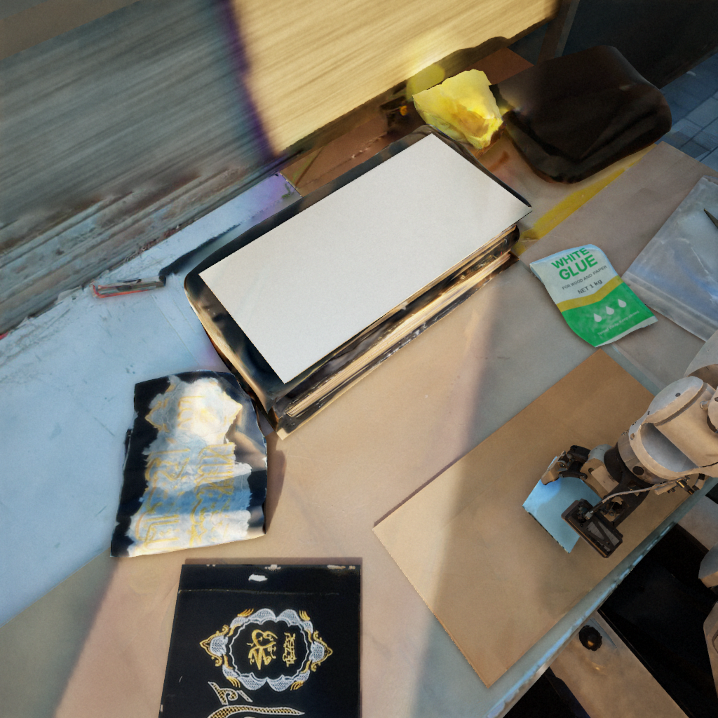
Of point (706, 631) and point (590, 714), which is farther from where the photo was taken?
point (590, 714)

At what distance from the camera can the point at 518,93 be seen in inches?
45.40

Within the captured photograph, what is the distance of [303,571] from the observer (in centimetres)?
78.3

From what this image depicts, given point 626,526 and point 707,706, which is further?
point 707,706

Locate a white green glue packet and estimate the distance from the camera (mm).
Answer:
[597,291], 967 mm

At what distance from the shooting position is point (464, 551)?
785 mm

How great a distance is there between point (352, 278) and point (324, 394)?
0.720ft

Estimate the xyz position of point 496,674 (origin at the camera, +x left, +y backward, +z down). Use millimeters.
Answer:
(-197, -709, 451)

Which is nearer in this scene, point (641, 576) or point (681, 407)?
point (681, 407)

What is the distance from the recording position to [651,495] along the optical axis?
31.86 inches

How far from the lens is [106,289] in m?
1.047

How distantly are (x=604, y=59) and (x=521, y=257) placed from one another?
1.996 ft

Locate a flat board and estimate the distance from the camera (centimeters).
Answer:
(319, 294), 83.2 centimeters

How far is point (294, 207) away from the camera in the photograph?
3.043 ft

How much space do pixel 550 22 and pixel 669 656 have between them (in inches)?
67.93

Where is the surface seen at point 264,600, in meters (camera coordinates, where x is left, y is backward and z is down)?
(0.146, -0.766, 0.373)

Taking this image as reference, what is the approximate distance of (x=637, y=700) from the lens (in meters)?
1.061

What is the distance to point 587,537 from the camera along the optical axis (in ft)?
2.031

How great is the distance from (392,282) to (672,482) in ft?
1.602
